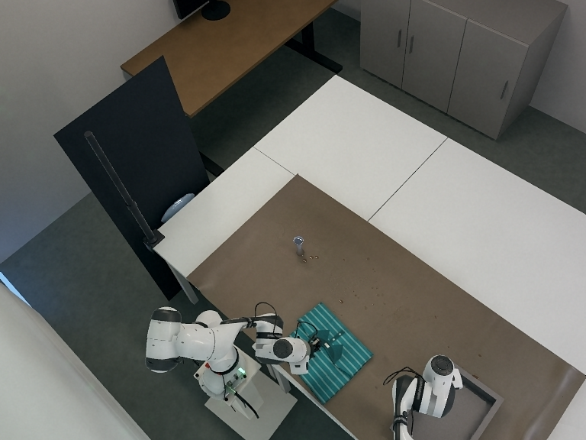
Figure out whether the spot at pixel (370, 316) or the spot at pixel (259, 333) is nearer the camera.
A. the spot at pixel (370, 316) B. the spot at pixel (259, 333)
=> B
Figure out whether the spot at pixel (403, 373) or the spot at pixel (495, 218) is nearer the camera.
A. the spot at pixel (495, 218) B. the spot at pixel (403, 373)
=> B
Figure out whether the spot at pixel (428, 160) or the spot at pixel (454, 423) is nearer the camera.
A. the spot at pixel (428, 160) B. the spot at pixel (454, 423)
=> B
distance from camera to the spot at pixel (362, 188)?
A. 188 centimetres B. 128 centimetres C. 277 centimetres
=> C
Measure how far the spot at pixel (428, 160) and the spot at pixel (403, 373) are from each other.
A. 200 centimetres B. 114 centimetres
=> B
What is the direct line distance between the spot at pixel (259, 333) and the spot at pixel (454, 423)?
A. 48 centimetres B. 85 centimetres
=> B
